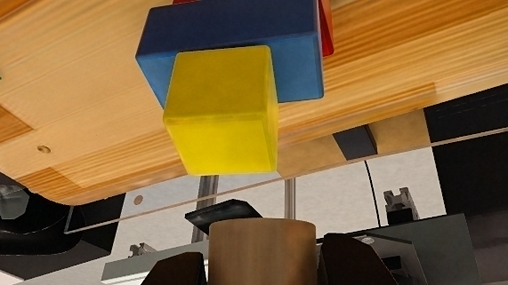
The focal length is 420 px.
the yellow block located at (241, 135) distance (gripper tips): 4.0 centimetres
